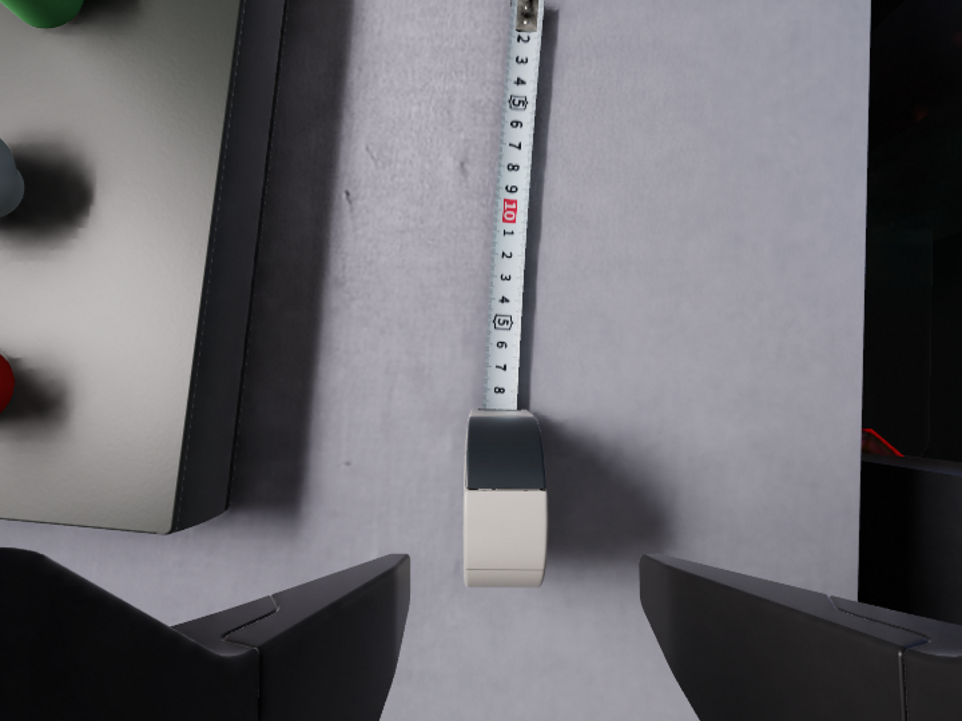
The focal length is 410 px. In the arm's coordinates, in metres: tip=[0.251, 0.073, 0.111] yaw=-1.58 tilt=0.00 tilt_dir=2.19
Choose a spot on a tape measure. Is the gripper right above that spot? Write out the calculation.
Tape measure: at (505, 541)
Where the gripper would land: (512, 530)
Offset right in the image ≈ -0.002 m
Offset up in the image ≈ -0.004 m
Image right, in the arm's axes = (cos(yaw), sin(yaw)) = (cos(-1.58), sin(-1.58)) = (-0.009, -1.000)
Image up, in the arm's axes = (-sin(yaw), cos(yaw)) = (1.000, -0.009)
Move = offset right · image right + offset up · image up = -0.002 · (-0.009, -1.000) + (-0.004) · (1.000, -0.009) = (-0.004, 0.002) m
New position = tip + move = (0.251, 0.073) + (-0.004, 0.002) = (0.247, 0.075) m
Distance to move = √((-0.004)² + 0.002²) = 0.004 m
Lined up (within 0.02 m)? 0.004 < 0.02, so yes
